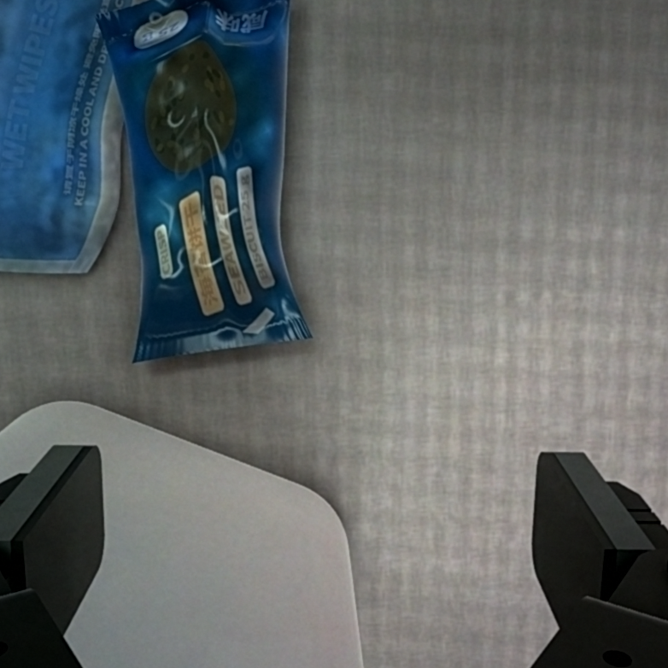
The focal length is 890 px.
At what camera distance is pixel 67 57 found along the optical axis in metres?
0.28

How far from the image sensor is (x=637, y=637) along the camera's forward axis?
0.278ft

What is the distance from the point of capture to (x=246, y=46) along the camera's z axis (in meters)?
0.27

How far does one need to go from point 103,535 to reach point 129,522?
0.09m

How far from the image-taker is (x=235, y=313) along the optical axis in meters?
0.30

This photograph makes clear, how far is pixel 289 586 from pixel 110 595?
55 millimetres

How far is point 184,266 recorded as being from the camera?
27.7 cm

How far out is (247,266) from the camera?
0.28 meters

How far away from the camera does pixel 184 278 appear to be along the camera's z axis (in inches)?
10.99

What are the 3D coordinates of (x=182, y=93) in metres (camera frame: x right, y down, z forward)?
(-0.045, -0.072, 0.265)

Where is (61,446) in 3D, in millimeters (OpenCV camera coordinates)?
(-44, 18, 146)

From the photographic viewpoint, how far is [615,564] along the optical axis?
0.12 metres

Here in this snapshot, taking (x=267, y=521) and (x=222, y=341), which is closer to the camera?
(x=267, y=521)

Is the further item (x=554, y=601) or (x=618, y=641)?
(x=554, y=601)

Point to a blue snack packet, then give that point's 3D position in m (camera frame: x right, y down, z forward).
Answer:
(218, 154), at (-0.035, -0.055, 0.271)

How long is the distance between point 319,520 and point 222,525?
4.4 centimetres

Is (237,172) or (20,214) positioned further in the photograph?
(20,214)
